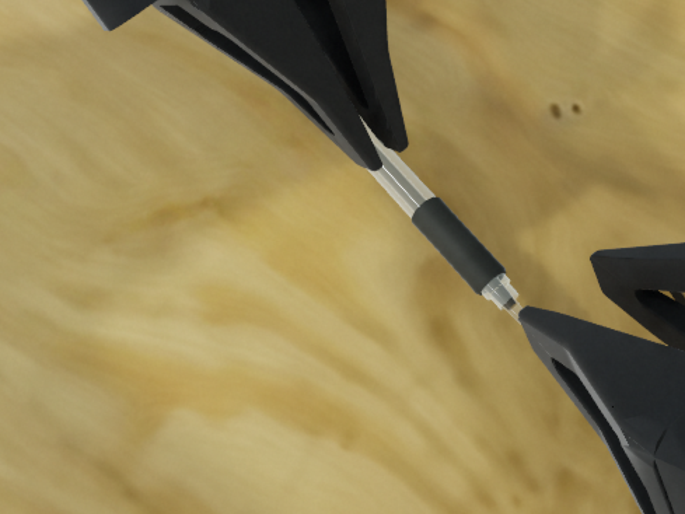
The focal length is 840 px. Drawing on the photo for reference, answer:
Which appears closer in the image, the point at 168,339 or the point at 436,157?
the point at 168,339

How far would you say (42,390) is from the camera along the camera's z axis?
0.270 meters

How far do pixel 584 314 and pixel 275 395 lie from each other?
0.335ft

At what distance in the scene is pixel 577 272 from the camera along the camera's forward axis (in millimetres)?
276

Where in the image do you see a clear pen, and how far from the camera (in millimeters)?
[401, 184], 245 millimeters

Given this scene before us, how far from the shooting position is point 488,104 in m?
0.302

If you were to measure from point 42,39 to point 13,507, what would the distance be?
0.572 ft

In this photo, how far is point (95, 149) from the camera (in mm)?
304

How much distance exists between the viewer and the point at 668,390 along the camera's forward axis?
0.144 m

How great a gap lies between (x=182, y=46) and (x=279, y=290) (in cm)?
10.8

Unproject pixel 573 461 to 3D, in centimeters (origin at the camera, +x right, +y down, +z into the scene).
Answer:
(6.9, 6.1, 25.3)

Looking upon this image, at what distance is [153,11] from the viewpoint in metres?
0.327

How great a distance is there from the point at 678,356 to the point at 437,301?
0.126 m

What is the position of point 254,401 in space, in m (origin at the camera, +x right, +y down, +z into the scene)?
(-0.028, 0.045, 0.265)

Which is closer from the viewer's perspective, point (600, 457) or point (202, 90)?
point (600, 457)

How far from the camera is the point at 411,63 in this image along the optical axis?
311mm

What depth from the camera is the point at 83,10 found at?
0.329m
